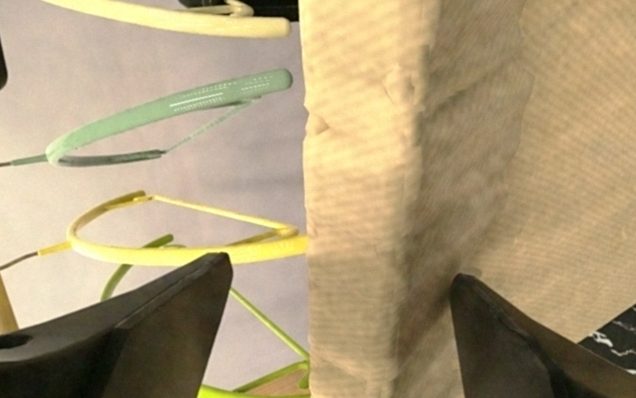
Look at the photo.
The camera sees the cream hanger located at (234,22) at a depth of 28.9cm.
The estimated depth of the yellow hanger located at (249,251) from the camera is 29.4cm.
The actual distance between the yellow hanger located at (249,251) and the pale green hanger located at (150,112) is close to 9.5cm.
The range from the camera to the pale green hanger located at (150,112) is 26.9cm.
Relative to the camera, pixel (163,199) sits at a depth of 57.5cm.
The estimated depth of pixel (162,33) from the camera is 74.1cm.
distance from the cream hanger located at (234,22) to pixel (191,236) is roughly 54.8cm
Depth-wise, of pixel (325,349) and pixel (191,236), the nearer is pixel (325,349).
